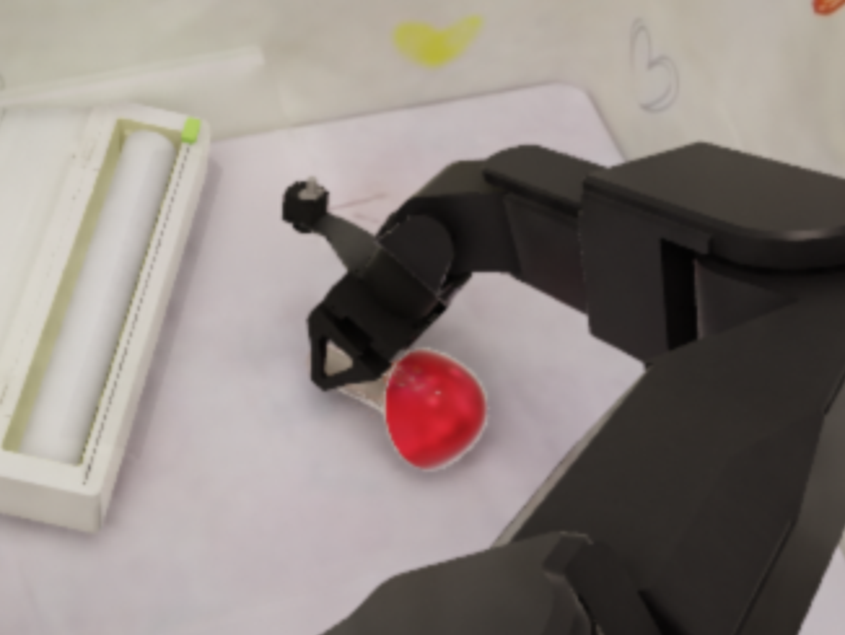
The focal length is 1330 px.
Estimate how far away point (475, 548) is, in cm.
98.5
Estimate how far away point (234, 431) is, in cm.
101.2
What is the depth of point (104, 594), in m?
0.930
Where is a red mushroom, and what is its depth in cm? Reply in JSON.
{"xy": [428, 382], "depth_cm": 96.9}
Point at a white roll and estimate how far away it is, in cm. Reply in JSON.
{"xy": [42, 423], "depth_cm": 92.6}
